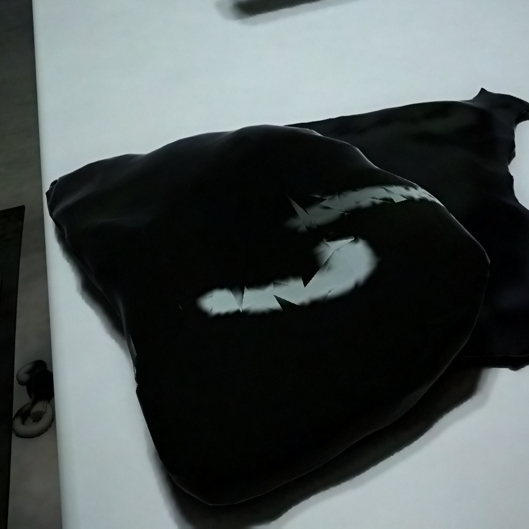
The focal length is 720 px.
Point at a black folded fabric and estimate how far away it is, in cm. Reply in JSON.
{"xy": [248, 330], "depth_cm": 14.7}
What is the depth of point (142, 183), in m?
0.193
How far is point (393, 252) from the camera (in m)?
0.152
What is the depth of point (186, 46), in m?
0.313
